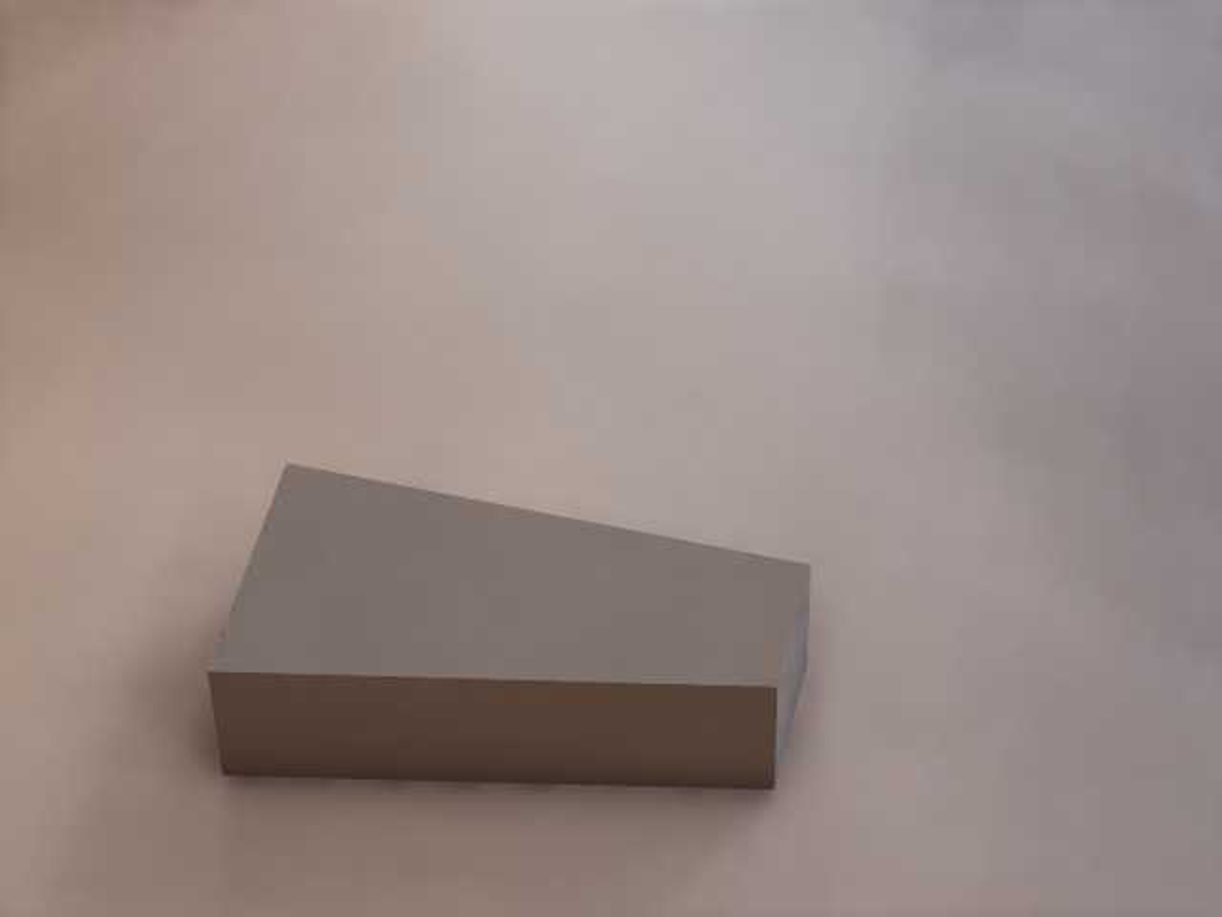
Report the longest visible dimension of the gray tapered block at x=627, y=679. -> 148 mm
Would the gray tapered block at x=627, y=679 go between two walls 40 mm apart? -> no
